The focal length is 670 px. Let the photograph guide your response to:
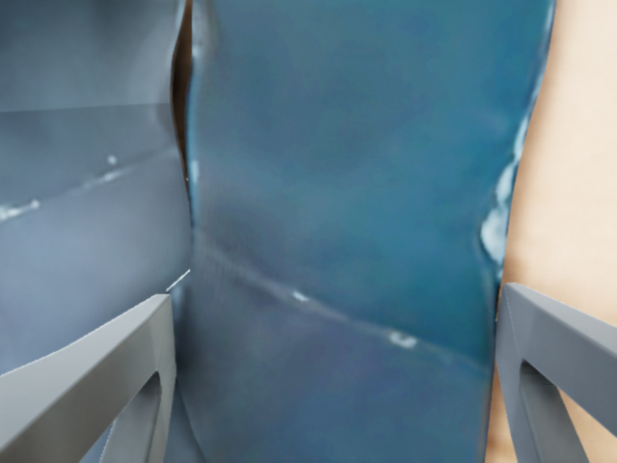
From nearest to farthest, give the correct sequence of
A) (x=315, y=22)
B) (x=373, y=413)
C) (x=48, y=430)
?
(x=48, y=430) < (x=315, y=22) < (x=373, y=413)

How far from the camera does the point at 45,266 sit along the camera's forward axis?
124 mm

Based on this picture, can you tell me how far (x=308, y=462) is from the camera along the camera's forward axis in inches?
5.12

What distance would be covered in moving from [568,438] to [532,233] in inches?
1.35

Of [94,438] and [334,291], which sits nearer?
[94,438]

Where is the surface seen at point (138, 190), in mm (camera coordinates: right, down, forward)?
(-30, -7, 120)

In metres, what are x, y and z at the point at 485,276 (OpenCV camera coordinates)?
(0.031, 0.008, 0.118)

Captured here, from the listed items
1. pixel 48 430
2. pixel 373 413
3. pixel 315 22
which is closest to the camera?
pixel 48 430

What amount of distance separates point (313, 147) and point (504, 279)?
0.042 metres

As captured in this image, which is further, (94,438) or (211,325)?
(211,325)

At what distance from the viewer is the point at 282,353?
0.123 metres

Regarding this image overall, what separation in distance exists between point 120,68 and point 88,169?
0.019 meters

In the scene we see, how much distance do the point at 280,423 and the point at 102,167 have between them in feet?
0.189

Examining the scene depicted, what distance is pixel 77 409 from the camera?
7.6 centimetres

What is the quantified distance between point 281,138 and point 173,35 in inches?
1.03

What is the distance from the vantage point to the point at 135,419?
10.8 centimetres

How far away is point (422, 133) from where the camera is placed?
4.34 inches

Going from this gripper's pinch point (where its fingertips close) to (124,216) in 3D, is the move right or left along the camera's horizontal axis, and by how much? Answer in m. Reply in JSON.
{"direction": "left", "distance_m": 0.038}

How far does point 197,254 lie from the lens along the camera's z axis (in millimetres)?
117

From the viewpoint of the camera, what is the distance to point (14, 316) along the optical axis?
126mm

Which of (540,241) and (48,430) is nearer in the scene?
(48,430)

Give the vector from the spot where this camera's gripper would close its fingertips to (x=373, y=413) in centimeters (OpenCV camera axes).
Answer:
(0.7, 1.8, 0.4)

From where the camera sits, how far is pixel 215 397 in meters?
0.126

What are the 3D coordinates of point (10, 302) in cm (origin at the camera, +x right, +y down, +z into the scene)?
(-5.5, 1.3, 12.5)

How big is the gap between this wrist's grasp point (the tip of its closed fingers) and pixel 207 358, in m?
0.024

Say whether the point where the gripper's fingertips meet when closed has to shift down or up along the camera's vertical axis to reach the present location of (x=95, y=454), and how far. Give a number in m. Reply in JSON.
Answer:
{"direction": "down", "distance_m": 0.028}

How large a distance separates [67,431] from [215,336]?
5.0 centimetres
